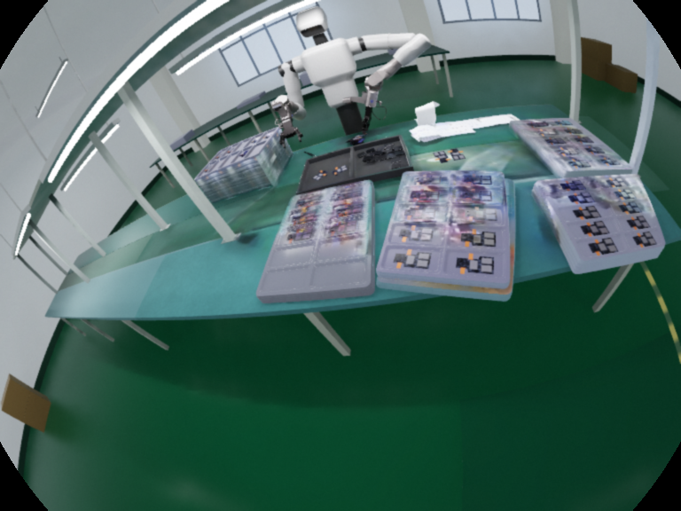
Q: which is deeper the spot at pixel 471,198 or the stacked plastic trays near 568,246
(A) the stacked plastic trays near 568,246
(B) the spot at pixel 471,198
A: (B)
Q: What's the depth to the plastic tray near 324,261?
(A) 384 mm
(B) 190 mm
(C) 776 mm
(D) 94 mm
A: (C)
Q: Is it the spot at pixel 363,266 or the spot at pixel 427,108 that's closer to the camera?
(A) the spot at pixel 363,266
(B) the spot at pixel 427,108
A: (A)
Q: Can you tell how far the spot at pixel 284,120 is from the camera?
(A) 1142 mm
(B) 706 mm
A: (A)
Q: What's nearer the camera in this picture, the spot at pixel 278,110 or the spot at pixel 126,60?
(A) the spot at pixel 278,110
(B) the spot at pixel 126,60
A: (B)
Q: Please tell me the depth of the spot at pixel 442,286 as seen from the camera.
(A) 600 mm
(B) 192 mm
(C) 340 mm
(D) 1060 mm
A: (A)
